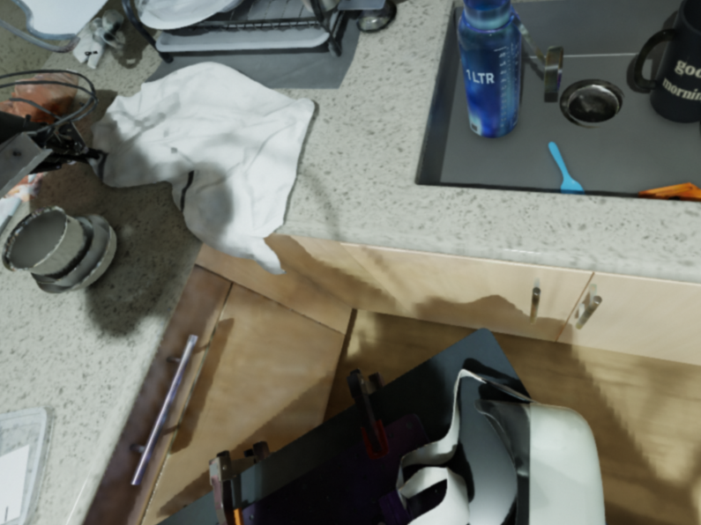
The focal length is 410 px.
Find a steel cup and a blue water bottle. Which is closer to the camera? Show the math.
Steel cup: at (36, 241), depth ~ 64.2 cm
Blue water bottle: at (498, 24), depth ~ 56.9 cm
Comparison: 56.9 < 64.2
Closer to the camera: blue water bottle
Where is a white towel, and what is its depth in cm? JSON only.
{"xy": [219, 188], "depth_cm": 64.6}
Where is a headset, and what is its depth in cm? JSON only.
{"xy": [548, 469], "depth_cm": 40.8}
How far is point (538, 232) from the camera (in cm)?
52.2
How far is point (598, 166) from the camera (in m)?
0.713
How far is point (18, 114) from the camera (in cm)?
80.9
